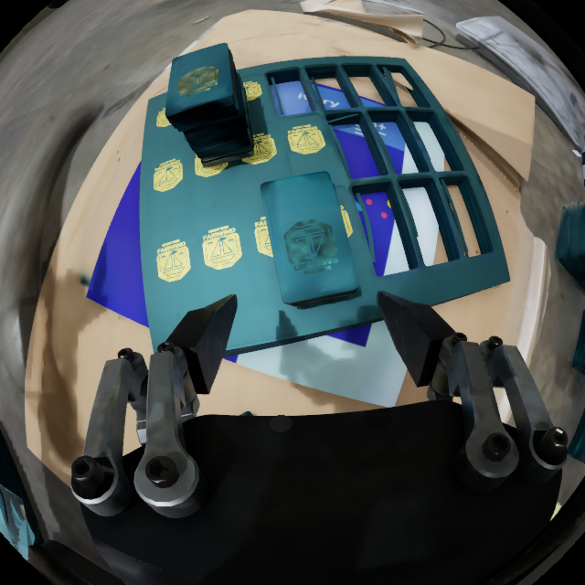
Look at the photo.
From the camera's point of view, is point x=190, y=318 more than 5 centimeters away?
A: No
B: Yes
B
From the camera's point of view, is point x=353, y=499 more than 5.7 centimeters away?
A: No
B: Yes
A
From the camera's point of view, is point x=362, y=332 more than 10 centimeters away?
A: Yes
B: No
A
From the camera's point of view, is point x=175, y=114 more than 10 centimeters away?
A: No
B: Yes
B
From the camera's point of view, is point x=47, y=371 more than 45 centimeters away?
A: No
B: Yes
A
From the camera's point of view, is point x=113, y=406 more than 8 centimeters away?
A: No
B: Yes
A
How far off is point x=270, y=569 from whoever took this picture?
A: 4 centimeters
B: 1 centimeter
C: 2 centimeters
C
